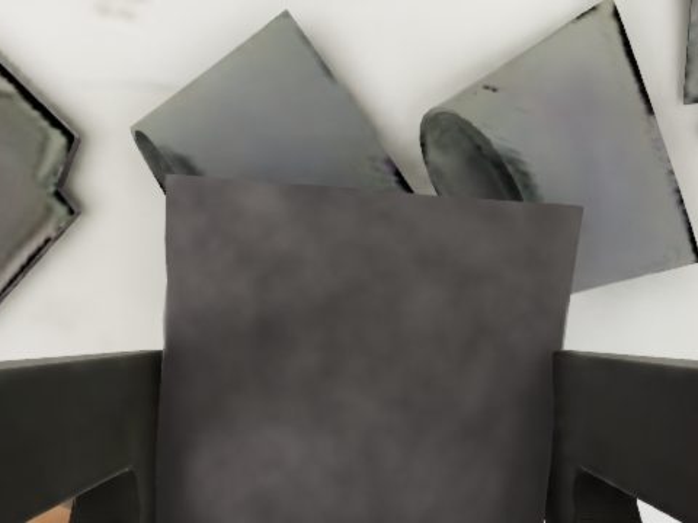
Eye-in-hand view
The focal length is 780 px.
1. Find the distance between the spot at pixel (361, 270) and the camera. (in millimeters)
Close to 76 mm.
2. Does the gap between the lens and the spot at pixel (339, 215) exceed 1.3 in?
Yes
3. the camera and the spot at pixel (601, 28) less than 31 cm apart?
Yes
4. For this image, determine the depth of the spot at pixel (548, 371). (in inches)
3.0 in, roughly.
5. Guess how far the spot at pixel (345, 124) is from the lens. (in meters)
The camera is 0.127 m from the spot at pixel (345, 124).
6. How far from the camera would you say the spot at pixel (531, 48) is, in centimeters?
Looks like 12.6 cm.
